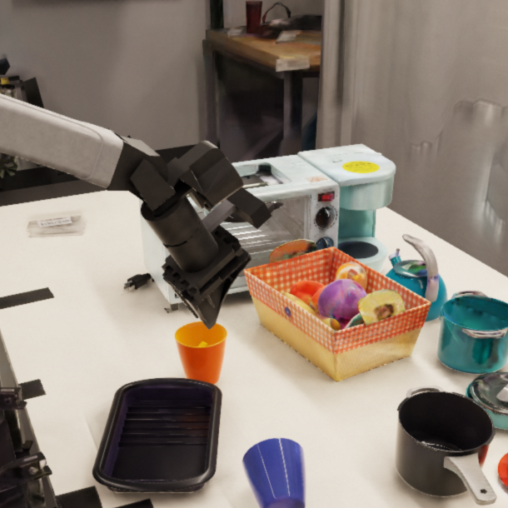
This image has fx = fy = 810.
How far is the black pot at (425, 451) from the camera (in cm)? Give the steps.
Real size ≈ 13.5 cm
Opposite edges: (445, 391), (445, 496)
Apparent size = 496 - 391 = 105 px
Depth = focal length · real size / apparent size = 810 · 13.5 / 105 = 104.1 cm
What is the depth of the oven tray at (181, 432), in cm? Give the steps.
Real size ≈ 15.3 cm
Opposite edges: (104, 431), (218, 441)
Apparent size = √((218 - 104)² + (441 - 431)²) = 114 px
Depth = focal length · real size / apparent size = 810 · 15.3 / 114 = 108.7 cm
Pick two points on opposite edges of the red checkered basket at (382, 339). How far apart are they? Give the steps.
Real size ≈ 29.3 cm
Opposite edges: (254, 267), (408, 356)
Apparent size = √((408 - 254)² + (356 - 267)²) = 178 px
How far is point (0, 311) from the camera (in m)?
1.466
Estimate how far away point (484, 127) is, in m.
2.215
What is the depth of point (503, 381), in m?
1.154
